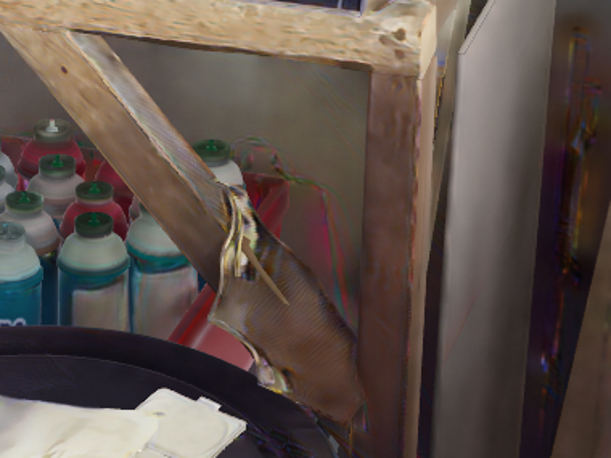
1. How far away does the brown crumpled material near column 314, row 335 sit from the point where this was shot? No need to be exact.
Approximately 264 cm
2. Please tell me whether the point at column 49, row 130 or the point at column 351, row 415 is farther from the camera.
The point at column 49, row 130
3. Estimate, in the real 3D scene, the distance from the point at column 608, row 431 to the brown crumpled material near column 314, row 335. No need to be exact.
Approximately 35 cm
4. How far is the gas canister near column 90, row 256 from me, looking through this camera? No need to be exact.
Approximately 296 cm
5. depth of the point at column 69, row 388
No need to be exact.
Approximately 271 cm
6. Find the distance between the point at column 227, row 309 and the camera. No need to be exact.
Approximately 263 cm
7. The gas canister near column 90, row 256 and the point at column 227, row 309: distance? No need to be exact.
Approximately 36 cm
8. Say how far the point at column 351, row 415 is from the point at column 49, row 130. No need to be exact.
Approximately 62 cm
